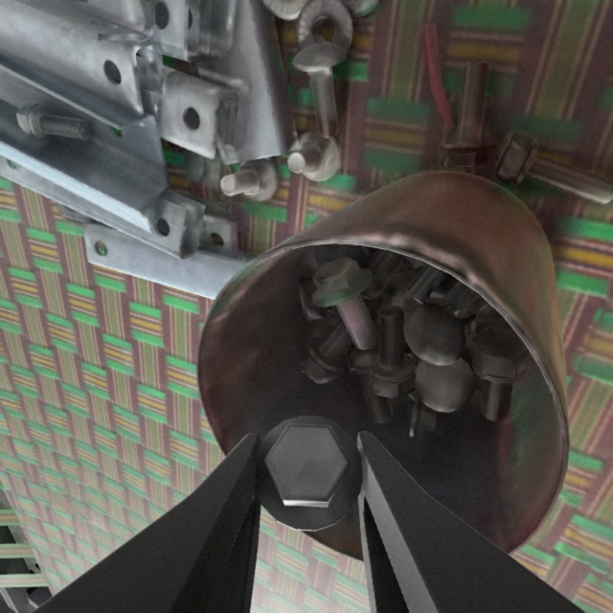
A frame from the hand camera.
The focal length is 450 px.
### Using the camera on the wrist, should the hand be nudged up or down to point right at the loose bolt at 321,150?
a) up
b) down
a)

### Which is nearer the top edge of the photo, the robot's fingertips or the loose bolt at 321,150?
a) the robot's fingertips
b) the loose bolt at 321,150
b)

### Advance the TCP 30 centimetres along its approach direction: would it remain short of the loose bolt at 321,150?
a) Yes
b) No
b)

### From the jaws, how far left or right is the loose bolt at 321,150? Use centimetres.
0.6 centimetres to the right

